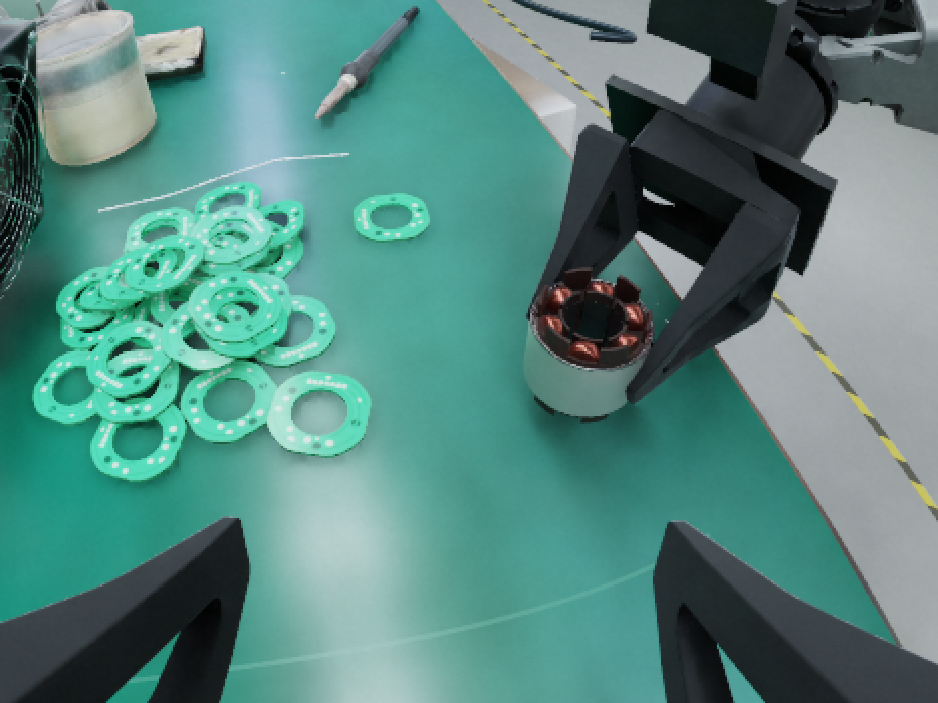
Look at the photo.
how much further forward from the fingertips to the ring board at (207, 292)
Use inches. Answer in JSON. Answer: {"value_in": 7.1}
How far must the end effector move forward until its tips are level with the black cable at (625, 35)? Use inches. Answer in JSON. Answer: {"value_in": 11.1}
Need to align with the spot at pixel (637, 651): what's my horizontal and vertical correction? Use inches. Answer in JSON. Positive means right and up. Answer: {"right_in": 2.5, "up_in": -3.9}
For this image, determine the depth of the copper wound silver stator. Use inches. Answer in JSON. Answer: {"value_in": 9.7}
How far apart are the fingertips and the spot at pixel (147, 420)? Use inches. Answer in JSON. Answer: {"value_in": 7.7}
